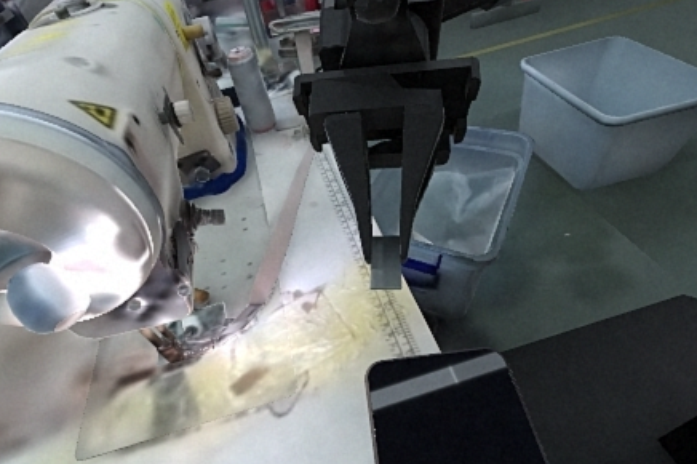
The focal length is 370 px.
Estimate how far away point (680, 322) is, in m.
0.79
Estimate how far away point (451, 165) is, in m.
1.32
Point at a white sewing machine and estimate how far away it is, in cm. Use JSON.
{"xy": [98, 74], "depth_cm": 20.3}
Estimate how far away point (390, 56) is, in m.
0.19
